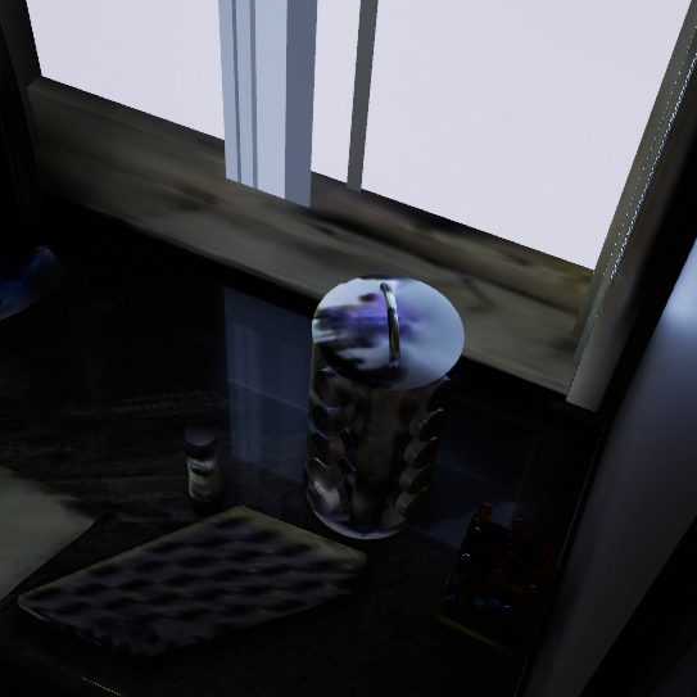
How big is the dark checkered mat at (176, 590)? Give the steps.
True span ≈ 35.7 cm
Endpoints: (59, 627), (334, 541)
Span in pixels = √((334 − 59)² + (627 − 541)²) = 288 px
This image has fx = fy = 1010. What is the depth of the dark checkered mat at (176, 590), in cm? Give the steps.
Depth = focal length × true span / span in pixels = 1010 × 35.7 / 288 = 125.2 cm
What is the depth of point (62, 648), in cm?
125.1
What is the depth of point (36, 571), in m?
1.311
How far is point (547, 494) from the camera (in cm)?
146.5
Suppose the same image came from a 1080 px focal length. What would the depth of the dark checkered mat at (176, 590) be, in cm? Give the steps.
Depth = focal length × true span / span in pixels = 1080 × 35.7 / 288 = 133.9 cm
